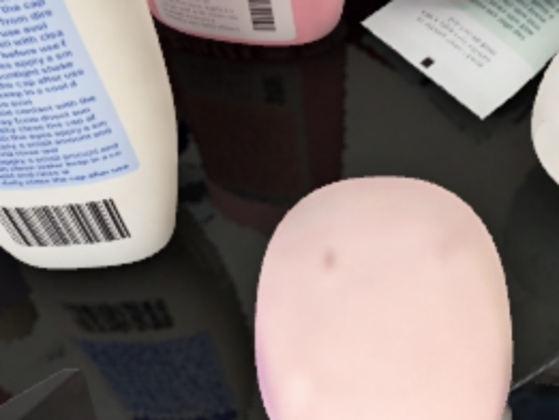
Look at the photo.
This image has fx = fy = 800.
Estimate the camera's range to point column 455, row 86. (in centimetres) Return JSON.
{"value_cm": 25.6}
Estimate the camera's range to the pink soap at column 384, row 301. (in centimetres) Return JSON.
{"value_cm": 19.1}
Estimate the camera's range to point column 437, row 320. (in centimetres) Return JSON.
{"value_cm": 18.7}
